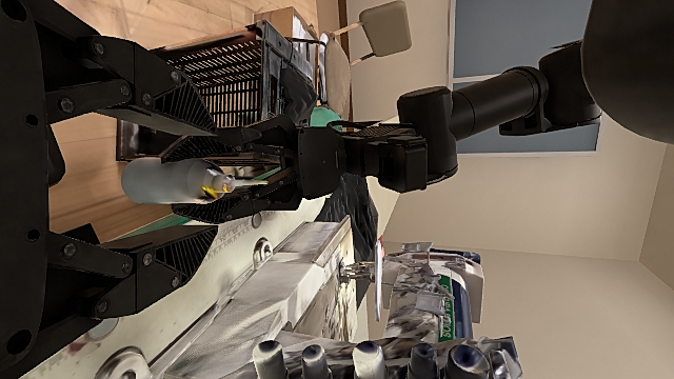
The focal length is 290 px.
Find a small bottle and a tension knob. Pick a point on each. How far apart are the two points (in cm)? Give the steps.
Small bottle: at (202, 173), depth ≈ 23.8 cm
Tension knob: at (270, 356), depth ≈ 21.7 cm
Offset across the image ≈ 15.0 cm
Depth offset = 23.8 − 21.7 = 2.1 cm
Straight-line distance = √(offset across the image² + depth offset²) = √(15.0² + 2.1²) = 15.1 cm
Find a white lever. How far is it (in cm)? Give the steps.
Pixel: (377, 291)
Edge pixels: (378, 240), (378, 321)
Apparent size = 321 − 240 = 81 px
Physical size ≈ 9.3 cm
Depth = focal length × physical size / apparent size = 290 × 9.3 / 81 = 33.3 cm
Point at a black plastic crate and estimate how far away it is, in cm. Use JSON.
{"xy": [268, 83], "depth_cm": 76.1}
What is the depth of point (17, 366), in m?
0.076
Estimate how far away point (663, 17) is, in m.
0.070
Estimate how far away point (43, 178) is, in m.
0.064
